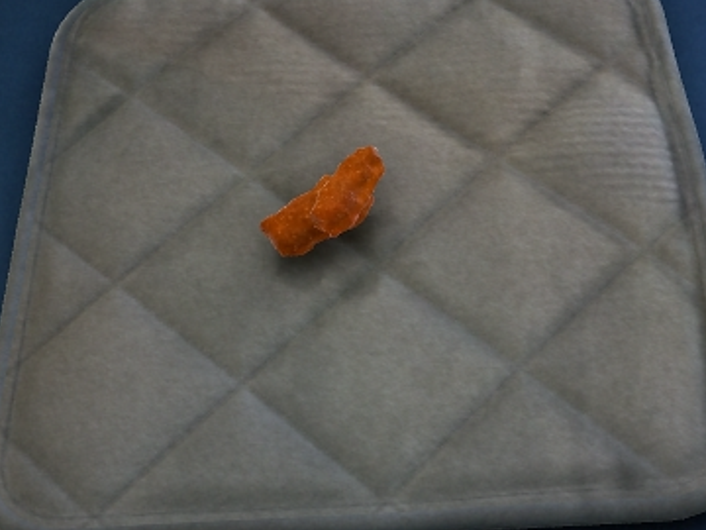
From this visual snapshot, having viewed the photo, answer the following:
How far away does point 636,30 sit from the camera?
16.63 inches

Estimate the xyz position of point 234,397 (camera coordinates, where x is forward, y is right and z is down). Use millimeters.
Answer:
(354, -33, 37)

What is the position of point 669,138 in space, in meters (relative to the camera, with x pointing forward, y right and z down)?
(0.395, 0.098, -0.039)

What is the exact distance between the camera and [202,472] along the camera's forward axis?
341mm

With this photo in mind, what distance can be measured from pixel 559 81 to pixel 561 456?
132 mm

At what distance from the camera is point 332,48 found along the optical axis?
42.6 cm

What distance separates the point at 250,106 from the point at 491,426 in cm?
13.7

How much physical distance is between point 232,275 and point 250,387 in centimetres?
3.8

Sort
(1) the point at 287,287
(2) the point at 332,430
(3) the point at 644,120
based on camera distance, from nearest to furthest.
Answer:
(2) the point at 332,430 → (1) the point at 287,287 → (3) the point at 644,120

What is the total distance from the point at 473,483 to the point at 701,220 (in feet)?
0.36

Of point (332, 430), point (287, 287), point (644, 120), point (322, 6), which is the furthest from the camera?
point (322, 6)

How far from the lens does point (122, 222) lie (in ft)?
1.28

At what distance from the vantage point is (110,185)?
40.0 cm

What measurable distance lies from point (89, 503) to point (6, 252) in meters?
0.10

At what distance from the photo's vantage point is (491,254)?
37.2 cm

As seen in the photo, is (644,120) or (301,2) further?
(301,2)

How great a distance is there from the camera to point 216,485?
0.34m

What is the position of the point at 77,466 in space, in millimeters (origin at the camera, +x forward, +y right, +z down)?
(346, -74, 54)

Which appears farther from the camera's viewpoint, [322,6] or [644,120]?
[322,6]

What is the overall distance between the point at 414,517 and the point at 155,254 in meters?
0.12

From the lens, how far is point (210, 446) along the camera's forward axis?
34.5cm

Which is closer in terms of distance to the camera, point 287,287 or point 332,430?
point 332,430

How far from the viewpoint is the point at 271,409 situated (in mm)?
351
